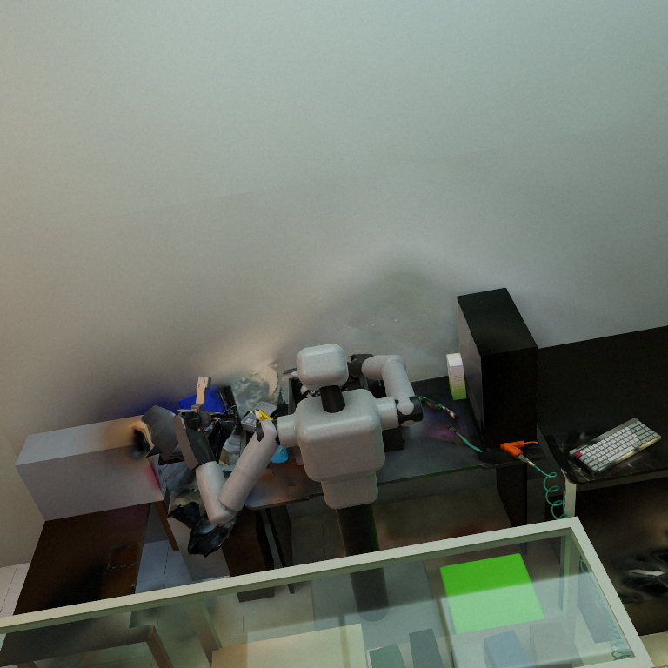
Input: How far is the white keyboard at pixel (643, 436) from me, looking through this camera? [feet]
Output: 8.2 feet
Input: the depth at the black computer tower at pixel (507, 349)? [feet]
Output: 8.0 feet
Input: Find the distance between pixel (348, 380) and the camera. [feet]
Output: 9.0 feet
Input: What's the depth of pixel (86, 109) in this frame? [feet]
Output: 7.7 feet
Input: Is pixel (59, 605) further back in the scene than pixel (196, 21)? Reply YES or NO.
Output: YES
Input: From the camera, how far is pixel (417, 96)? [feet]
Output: 8.0 feet
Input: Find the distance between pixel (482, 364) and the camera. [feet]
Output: 8.0 feet
